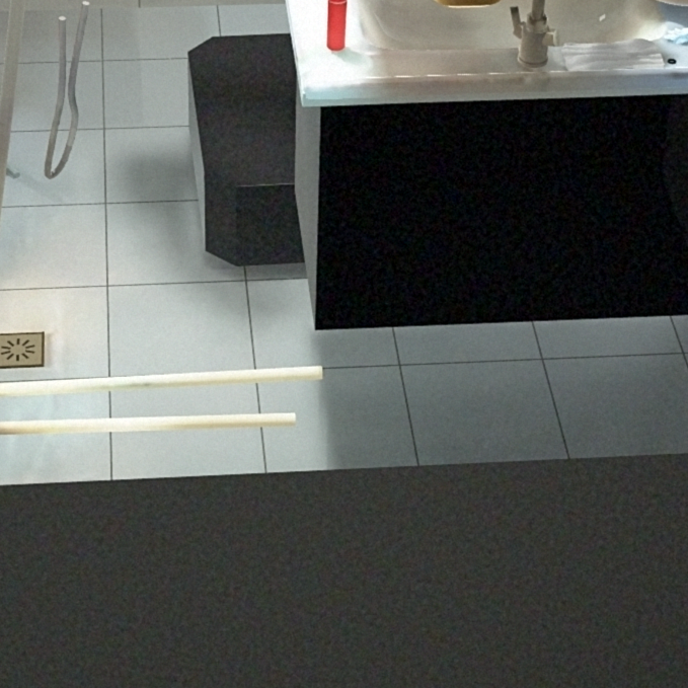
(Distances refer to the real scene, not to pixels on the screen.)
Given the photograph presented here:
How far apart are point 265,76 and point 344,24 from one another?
1116mm

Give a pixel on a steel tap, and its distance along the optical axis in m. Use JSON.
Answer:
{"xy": [539, 42], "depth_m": 3.680}

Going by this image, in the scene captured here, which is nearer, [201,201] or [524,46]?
[524,46]

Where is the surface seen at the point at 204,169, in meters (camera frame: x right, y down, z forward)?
(-0.294, -0.367, 4.521)

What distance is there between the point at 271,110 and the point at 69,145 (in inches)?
41.99

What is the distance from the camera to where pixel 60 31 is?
3553mm

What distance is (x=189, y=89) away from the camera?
487.2cm

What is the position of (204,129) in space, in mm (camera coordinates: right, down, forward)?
(-302, -464, 4638)

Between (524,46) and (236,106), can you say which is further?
(236,106)

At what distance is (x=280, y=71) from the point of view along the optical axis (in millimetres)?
4828

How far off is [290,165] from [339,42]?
0.836 metres

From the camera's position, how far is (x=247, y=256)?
4594 millimetres

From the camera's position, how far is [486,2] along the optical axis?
3556 mm

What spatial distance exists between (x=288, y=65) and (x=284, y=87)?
9.4 cm

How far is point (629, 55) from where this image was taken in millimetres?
3741

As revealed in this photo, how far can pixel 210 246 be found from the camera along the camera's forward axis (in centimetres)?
462.8

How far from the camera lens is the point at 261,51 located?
489.3 centimetres

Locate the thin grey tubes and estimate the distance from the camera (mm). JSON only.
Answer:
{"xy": [74, 125], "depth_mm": 3670}

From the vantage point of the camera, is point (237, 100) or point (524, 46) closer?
point (524, 46)
